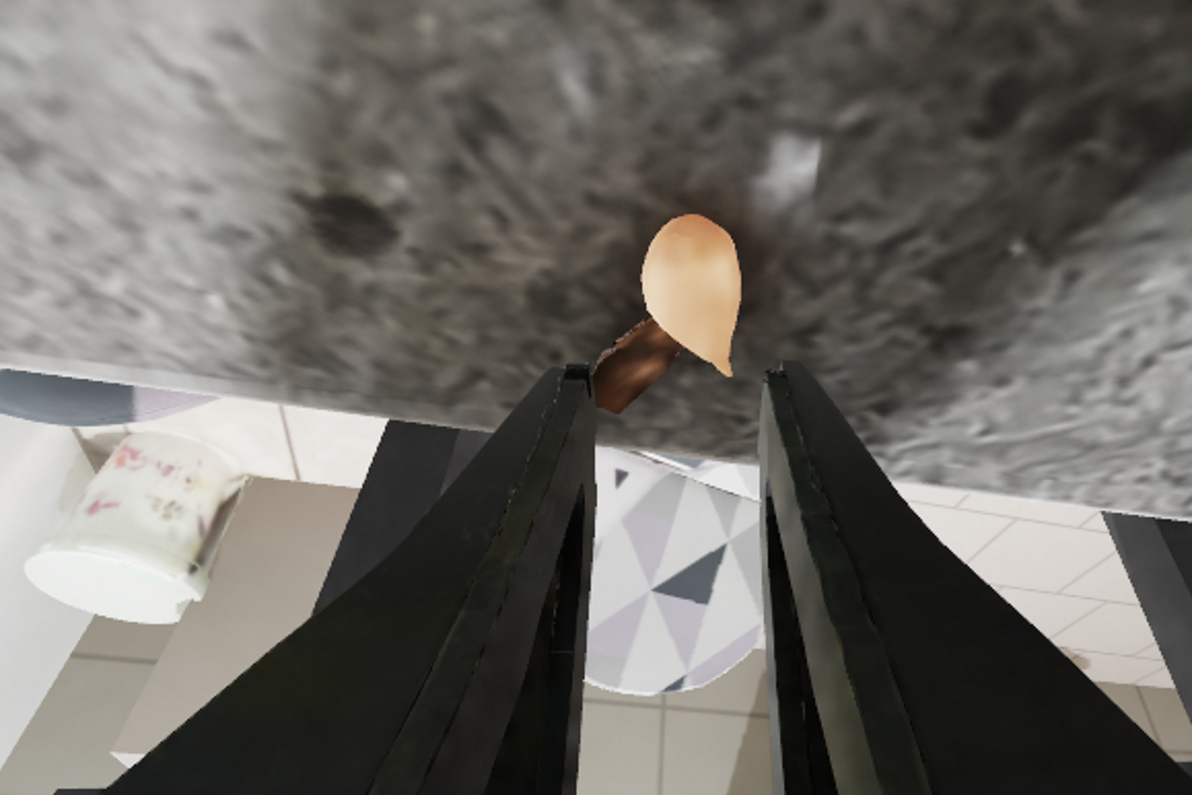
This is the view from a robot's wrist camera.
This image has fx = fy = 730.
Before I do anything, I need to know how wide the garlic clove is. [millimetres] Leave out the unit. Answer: 14
